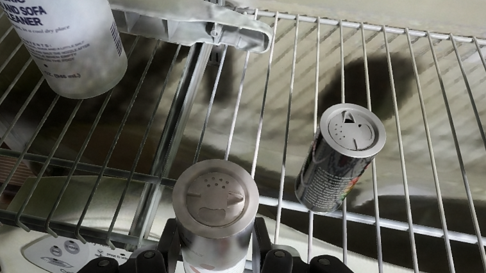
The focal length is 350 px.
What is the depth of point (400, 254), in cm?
109.3
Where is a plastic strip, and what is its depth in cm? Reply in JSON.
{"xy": [209, 24], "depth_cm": 40.6}
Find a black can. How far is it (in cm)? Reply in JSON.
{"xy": [334, 175], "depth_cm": 22.5}
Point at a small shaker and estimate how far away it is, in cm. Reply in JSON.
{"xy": [224, 207], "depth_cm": 16.2}
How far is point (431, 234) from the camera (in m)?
0.268
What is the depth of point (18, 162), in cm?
30.1
